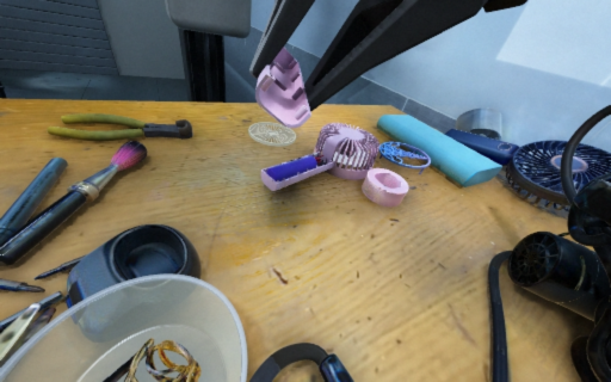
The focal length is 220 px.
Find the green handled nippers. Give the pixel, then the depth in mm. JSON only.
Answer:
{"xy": [174, 129], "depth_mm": 231}

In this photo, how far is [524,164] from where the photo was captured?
0.924 feet

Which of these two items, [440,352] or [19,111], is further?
[19,111]

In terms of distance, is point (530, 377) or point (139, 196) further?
point (139, 196)

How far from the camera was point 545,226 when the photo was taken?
24.5cm

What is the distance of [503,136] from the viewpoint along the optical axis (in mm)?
387

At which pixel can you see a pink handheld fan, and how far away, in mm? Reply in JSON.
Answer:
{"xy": [351, 140], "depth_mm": 229}

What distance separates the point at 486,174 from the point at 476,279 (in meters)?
0.179

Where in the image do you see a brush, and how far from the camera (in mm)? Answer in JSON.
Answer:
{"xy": [36, 229], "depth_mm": 118}

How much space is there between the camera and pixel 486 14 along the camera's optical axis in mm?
376

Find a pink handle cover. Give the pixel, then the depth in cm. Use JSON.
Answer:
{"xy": [287, 104], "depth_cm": 10.5}

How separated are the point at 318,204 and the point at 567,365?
184mm

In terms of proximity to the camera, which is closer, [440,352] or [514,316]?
[440,352]

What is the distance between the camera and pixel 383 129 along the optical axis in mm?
360

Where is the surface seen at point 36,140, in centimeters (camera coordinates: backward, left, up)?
(-18.9, 23.3, 4.4)

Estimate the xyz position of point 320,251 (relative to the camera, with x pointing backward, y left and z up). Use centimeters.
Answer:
(-15.8, -1.1, -4.4)

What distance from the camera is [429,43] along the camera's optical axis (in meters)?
0.460

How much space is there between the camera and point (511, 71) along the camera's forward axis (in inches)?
14.27

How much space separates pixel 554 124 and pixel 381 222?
0.367 m

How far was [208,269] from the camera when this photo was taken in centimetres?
13.2

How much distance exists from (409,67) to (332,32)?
32.6 centimetres
